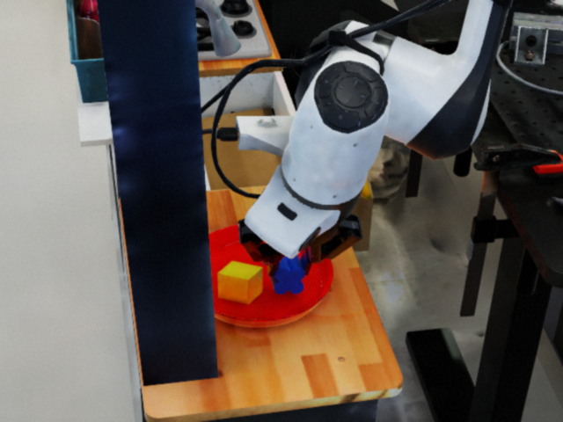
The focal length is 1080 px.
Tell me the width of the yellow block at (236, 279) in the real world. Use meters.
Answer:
around 0.06 metres
